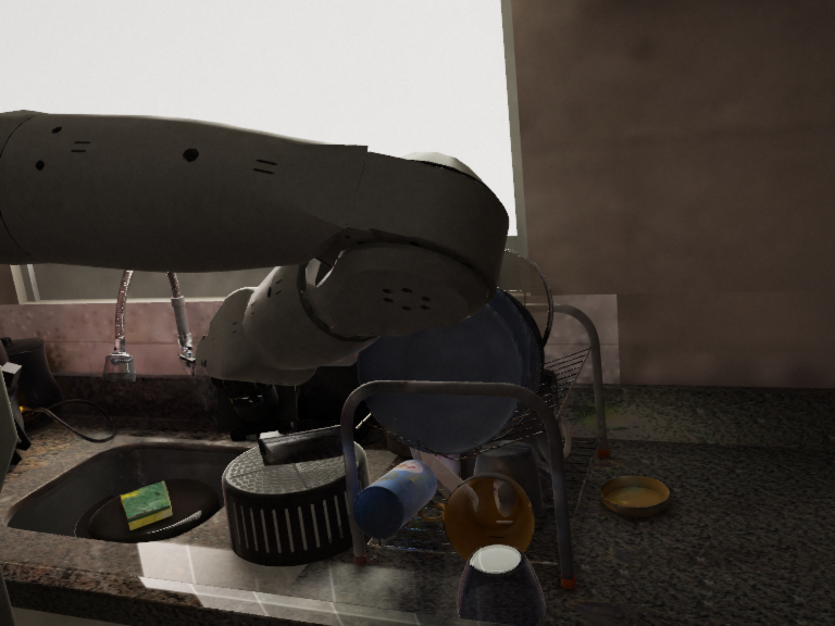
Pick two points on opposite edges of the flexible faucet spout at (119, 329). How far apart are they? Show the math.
Real size ≈ 16.7 cm
Opposite edges: (119, 286), (119, 382)
Apparent size = 382 - 286 = 96 px
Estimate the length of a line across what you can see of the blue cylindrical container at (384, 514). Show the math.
Real size ≈ 6.4 cm
Opposite edges: (377, 479), (412, 517)
Apparent size = sqrt((412 - 377)^2 + (517 - 479)^2) = 52 px
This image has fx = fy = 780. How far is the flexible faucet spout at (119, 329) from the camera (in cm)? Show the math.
Depth = focal length * real size / apparent size = 780 * 16.7 / 96 = 135.7 cm
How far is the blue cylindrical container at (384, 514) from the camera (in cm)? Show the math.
Depth = focal length * real size / apparent size = 780 * 6.4 / 52 = 96.0 cm
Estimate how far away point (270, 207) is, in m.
0.495
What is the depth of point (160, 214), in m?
0.510
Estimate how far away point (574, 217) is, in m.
1.245
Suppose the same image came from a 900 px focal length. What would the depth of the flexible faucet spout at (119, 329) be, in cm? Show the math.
Depth = focal length * real size / apparent size = 900 * 16.7 / 96 = 156.6 cm
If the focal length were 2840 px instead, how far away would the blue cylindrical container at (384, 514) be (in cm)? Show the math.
Depth = focal length * real size / apparent size = 2840 * 6.4 / 52 = 349.5 cm
